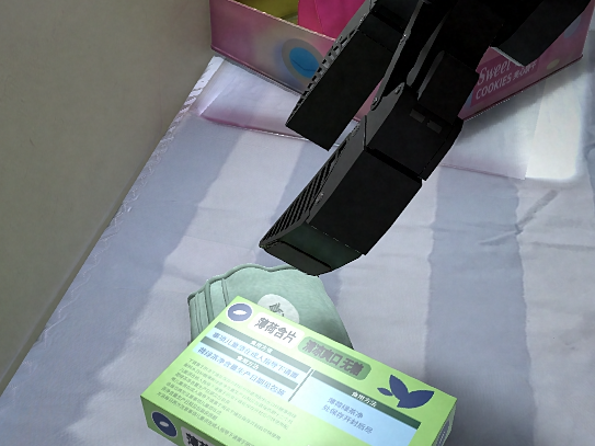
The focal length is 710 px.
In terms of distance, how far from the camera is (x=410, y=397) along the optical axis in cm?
32.0

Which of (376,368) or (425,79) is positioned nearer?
(425,79)

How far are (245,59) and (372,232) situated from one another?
0.51 metres

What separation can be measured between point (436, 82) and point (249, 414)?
6.65 inches

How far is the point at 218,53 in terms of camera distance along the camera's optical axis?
755 mm

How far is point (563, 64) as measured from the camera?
2.399 ft

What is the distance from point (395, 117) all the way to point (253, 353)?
157 mm

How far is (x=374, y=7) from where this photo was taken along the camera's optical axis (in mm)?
328

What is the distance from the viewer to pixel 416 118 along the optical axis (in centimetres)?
22.9

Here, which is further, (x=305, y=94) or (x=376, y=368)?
(x=305, y=94)

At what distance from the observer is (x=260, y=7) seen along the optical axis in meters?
0.80

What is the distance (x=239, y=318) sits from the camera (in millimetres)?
358

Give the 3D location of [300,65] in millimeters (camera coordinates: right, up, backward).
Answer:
(3, 148, -662)

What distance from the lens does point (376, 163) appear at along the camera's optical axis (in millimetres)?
235

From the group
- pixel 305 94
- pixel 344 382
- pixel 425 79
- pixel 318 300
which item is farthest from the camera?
pixel 318 300

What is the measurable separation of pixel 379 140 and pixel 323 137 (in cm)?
14.2

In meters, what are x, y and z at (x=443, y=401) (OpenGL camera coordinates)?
(0.065, -0.080, -0.318)

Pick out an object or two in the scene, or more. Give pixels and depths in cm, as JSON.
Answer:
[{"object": "green flat medicine box", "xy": [272, 409], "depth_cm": 31.6}]
